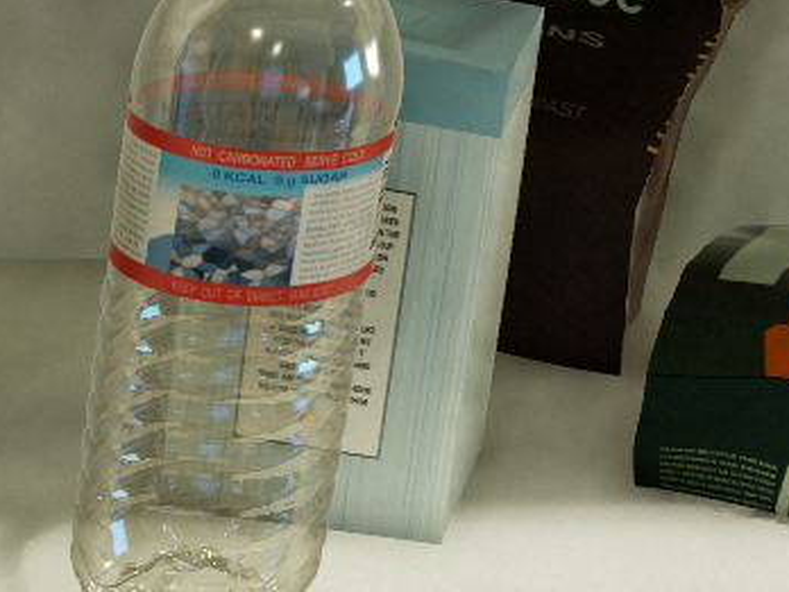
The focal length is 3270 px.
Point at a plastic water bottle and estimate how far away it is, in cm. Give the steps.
Pixel: (259, 296)
Edges: (113, 210), (375, 247)
Size in the image = sqrt((375 - 113)**2 + (247 - 210)**2) = 265 px
Actual size ~ 6.2 cm
Distance = focal length * actual size / size in the image = 3270 * 6.2 / 265 = 76.5 cm
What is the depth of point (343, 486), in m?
0.87
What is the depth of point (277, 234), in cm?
75.4
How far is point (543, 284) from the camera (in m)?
1.00
